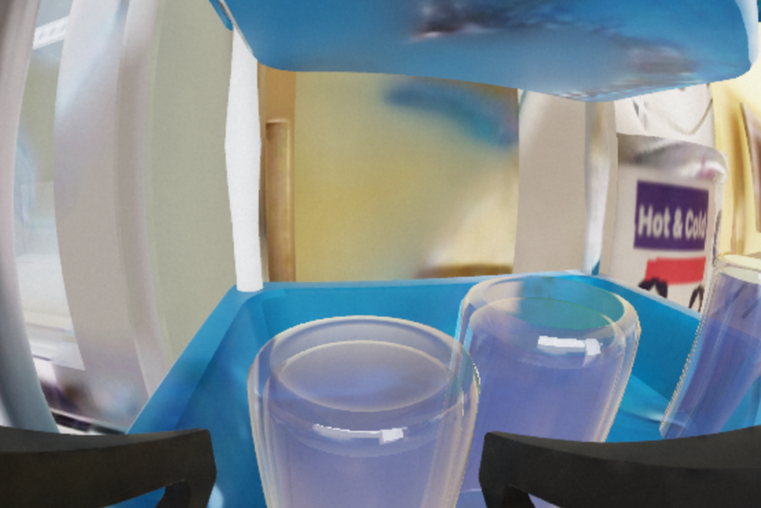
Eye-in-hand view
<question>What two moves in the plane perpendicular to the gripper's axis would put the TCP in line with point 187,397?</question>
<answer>Left: 0.08 m, then down: 0.02 m</answer>
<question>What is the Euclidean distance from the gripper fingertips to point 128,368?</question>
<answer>0.21 m</answer>
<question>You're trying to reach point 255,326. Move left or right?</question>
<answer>Left</answer>
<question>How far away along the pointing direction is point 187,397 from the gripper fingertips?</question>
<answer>0.07 m</answer>
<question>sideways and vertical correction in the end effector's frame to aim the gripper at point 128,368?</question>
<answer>Left: 0.16 m, then down: 0.04 m</answer>
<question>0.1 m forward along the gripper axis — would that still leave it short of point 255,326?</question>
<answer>Yes</answer>
